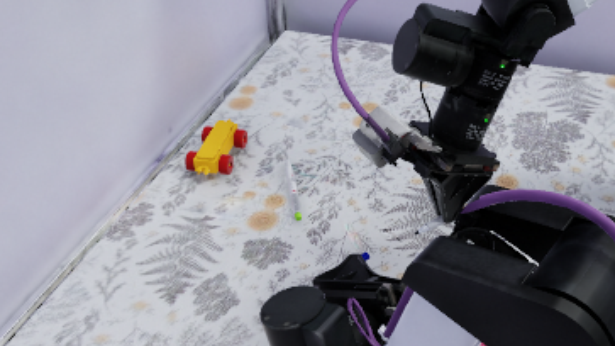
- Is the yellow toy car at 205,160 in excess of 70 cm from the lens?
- Yes
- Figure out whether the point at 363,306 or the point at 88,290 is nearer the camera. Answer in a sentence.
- The point at 363,306 is the nearer one.
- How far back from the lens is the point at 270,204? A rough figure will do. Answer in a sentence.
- It's 107 cm away.
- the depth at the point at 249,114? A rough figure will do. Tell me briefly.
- Maybe 125 cm.
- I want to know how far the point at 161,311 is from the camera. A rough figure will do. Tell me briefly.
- 93 cm.
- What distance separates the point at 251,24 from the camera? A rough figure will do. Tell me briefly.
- About 142 cm from the camera.
